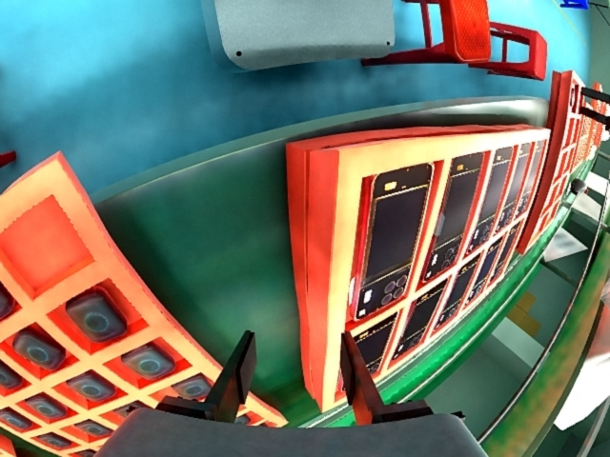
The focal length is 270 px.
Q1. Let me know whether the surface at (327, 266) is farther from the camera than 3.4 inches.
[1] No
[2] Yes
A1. 2

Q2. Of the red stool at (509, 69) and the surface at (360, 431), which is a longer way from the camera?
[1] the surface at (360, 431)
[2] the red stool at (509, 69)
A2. 2

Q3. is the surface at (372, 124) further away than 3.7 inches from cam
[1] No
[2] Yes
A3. 2

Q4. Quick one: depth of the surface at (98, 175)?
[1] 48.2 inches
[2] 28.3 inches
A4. 2

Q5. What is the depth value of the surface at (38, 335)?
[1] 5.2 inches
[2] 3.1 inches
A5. 1

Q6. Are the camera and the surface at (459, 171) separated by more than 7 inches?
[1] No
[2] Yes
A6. 2

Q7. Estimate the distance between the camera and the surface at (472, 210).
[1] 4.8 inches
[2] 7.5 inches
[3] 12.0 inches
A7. 3

